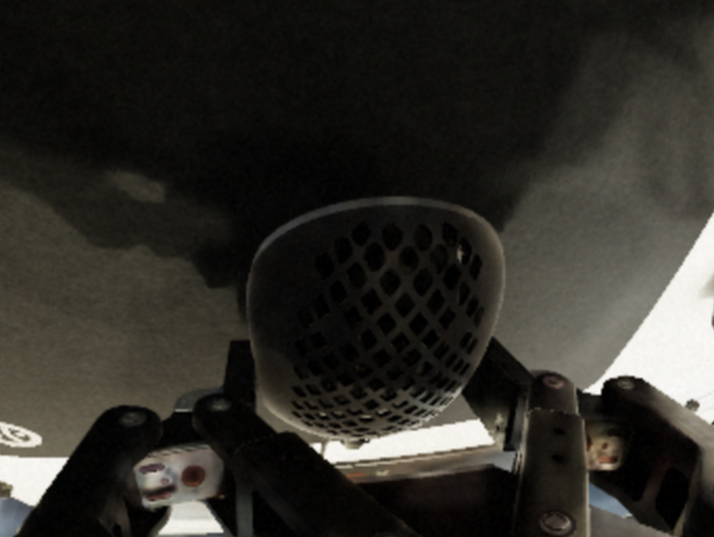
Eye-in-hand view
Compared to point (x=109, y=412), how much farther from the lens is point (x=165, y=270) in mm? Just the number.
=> 72
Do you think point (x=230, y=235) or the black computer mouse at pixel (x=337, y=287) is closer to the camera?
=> black computer mouse at pixel (x=337, y=287)
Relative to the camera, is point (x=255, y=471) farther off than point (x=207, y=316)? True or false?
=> False.
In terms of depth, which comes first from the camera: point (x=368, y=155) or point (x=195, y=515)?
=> point (x=368, y=155)
